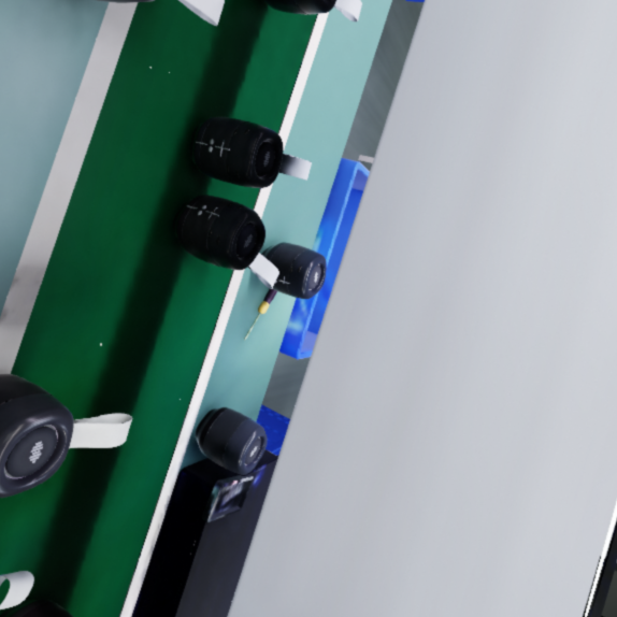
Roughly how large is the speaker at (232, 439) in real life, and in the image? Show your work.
Real span ≈ 16.6 cm
Endpoints: (200, 422), (262, 456)
Span in the image = √((262 - 200)² + (456 - 422)²) = 71 px
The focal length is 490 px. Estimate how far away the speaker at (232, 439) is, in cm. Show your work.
Distance = focal length × real span / span in the image = 490 × 16.6 / 71 = 114.6 cm
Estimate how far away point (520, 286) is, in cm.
56.6
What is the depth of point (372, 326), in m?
0.568
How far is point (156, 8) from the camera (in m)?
0.732
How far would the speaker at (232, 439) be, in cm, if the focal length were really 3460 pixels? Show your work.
Distance = focal length × real span / span in the image = 3460 × 16.6 / 71 = 809.0 cm
